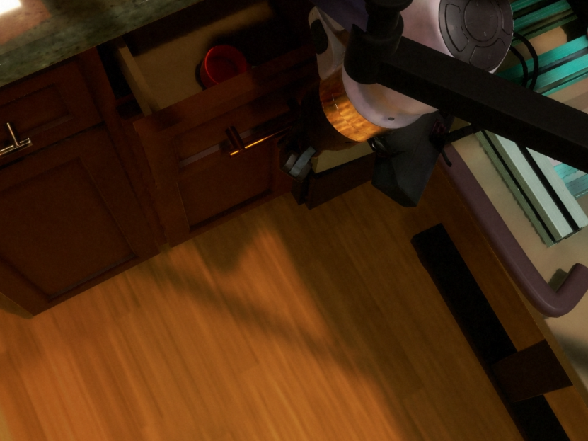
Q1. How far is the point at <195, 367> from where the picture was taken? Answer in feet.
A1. around 4.9 ft

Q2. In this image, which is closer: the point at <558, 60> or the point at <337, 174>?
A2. the point at <558, 60>

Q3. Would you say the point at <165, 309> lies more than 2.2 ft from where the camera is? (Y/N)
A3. Y

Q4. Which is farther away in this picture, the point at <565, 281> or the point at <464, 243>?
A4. the point at <464, 243>

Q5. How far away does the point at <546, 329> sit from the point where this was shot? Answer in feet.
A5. around 2.6 ft

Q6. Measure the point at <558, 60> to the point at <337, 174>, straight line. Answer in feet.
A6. around 2.1 ft

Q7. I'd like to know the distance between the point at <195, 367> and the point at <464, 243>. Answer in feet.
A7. around 2.1 ft

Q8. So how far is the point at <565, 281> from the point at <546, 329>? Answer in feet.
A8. around 0.2 ft

